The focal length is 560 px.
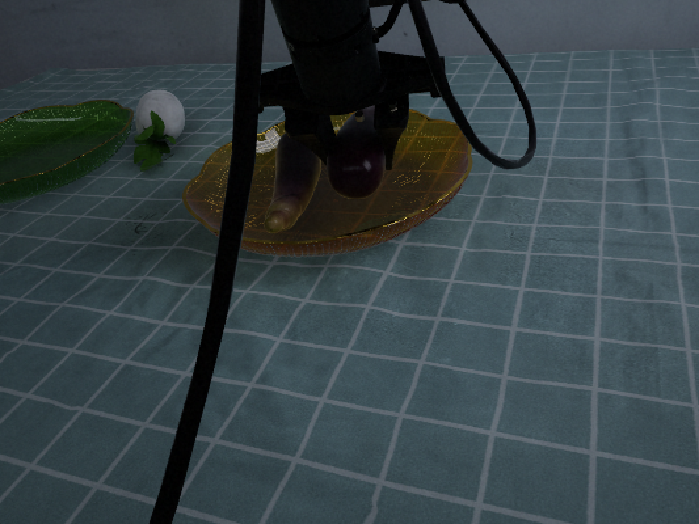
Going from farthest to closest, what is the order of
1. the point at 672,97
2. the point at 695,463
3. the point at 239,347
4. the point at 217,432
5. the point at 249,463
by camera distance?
the point at 672,97
the point at 239,347
the point at 217,432
the point at 249,463
the point at 695,463

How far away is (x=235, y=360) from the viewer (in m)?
0.356

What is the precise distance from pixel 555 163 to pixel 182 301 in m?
0.343

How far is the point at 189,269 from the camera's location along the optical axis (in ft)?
1.478

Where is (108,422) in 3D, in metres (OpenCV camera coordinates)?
(-0.141, 0.094, 0.333)

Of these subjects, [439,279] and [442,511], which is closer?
[442,511]

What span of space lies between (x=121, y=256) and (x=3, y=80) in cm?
96.6

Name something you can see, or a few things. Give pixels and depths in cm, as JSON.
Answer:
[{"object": "purple eggplant", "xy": [289, 189], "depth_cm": 46.1}, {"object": "green plate", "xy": [60, 132], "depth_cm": 75.3}, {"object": "white radish", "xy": [163, 130], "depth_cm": 64.2}]

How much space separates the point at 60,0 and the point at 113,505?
1.026 m

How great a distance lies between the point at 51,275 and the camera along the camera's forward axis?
1.576 feet

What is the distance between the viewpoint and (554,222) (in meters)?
0.426

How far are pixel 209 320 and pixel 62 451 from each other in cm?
26.6

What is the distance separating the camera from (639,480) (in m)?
0.250

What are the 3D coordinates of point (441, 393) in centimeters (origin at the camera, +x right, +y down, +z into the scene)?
(5.1, 7.3, 30.9)

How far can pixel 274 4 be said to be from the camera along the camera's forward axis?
1.077ft

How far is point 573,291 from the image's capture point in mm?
360

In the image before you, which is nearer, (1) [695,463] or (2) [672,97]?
(1) [695,463]

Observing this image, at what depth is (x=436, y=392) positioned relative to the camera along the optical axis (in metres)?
0.310
